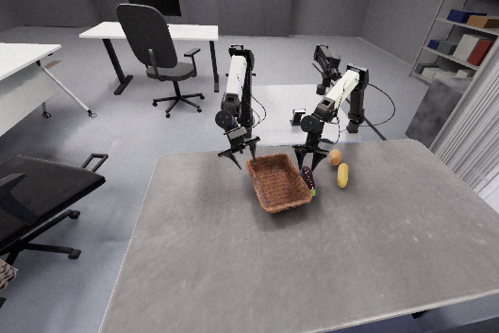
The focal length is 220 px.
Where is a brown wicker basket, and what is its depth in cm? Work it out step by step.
Position in the image: (272, 192)
Edge pixels: (254, 189), (298, 173)
Apparent span = √((298 - 254)² + (189 - 173)²) = 47 px
Physical span ≈ 19.5 cm
Distance = focal length · physical span / apparent span = 220 · 19.5 / 47 = 91.3 cm
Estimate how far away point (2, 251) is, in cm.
127.2
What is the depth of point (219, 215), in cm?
80.3
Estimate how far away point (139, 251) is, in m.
0.69
